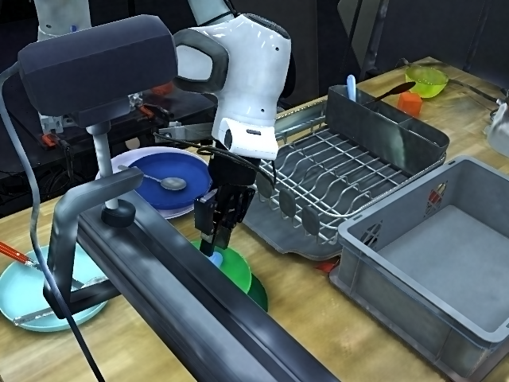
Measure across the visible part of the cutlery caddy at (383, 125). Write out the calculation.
Actual span ≈ 10.6 cm
Edge pixels: (371, 150), (394, 106)
Apparent span = √((394 - 371)² + (150 - 106)²) = 50 px
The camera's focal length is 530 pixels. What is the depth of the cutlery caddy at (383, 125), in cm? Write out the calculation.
Depth = focal length × actual span / apparent span = 530 × 10.6 / 50 = 112.4 cm
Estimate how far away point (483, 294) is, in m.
0.934
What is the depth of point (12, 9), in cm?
173.5
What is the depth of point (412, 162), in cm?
109.6
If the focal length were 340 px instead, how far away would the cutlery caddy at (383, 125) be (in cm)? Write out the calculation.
Depth = focal length × actual span / apparent span = 340 × 10.6 / 50 = 72.1 cm
